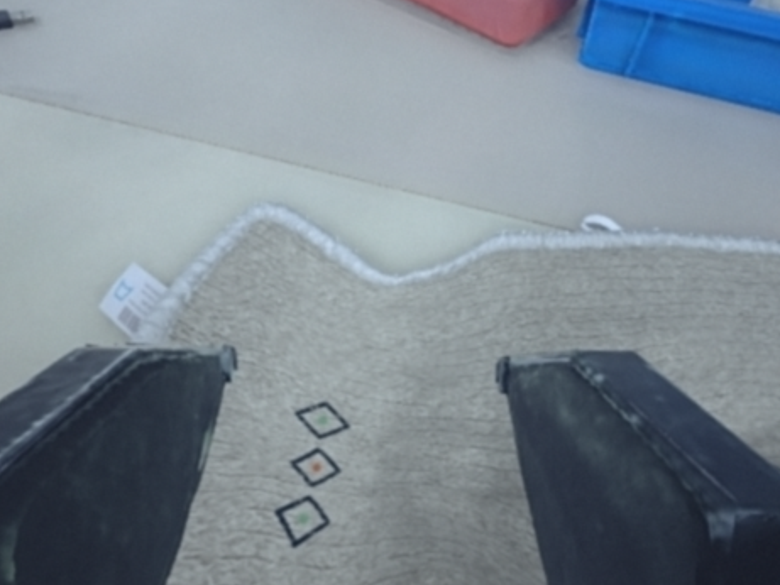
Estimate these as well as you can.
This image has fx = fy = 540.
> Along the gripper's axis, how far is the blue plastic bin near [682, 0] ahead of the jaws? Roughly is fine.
Around 0.27 m forward.
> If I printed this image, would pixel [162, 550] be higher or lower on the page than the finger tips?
In the image, pixel [162, 550] appears lower than the finger tips.
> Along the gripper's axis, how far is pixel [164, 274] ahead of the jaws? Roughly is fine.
Around 0.14 m forward.
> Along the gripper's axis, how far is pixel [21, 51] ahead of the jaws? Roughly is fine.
Around 0.27 m forward.
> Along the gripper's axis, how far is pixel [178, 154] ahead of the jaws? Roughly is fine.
Around 0.20 m forward.
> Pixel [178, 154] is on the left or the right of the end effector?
I'm going with left.
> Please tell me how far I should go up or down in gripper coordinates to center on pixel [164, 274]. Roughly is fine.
Move the gripper 0.02 m down.
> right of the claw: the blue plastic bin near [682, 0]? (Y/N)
Y
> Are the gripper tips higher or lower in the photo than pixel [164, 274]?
The gripper tips are lower in the photo.
